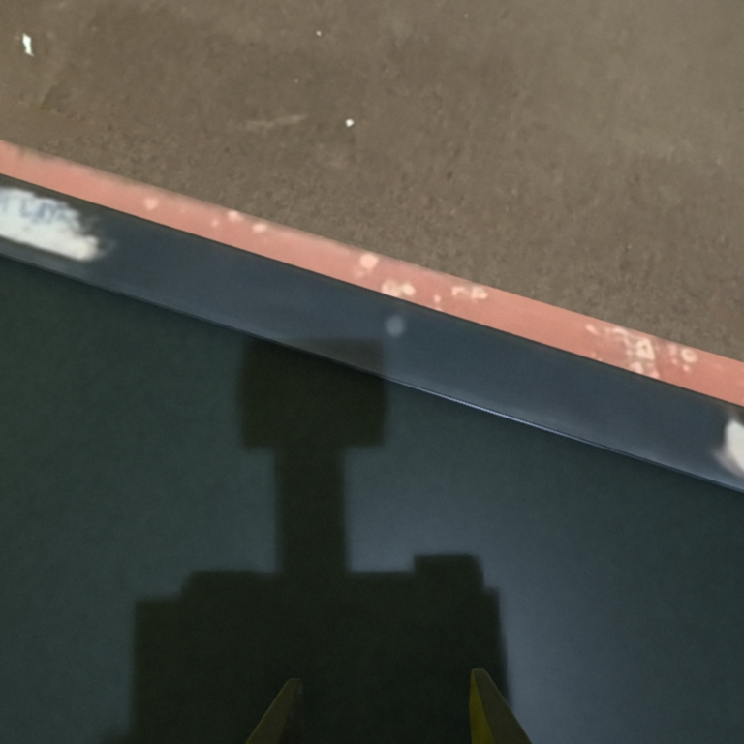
claw alignment to point (135, 366) - left by 0.084 meters, up by 0.060 meters
point (463, 367) alignment move from the tool axis - right by 0.025 meters, up by 0.059 meters
forward TCP travel left to point (135, 366) - 0.068 meters
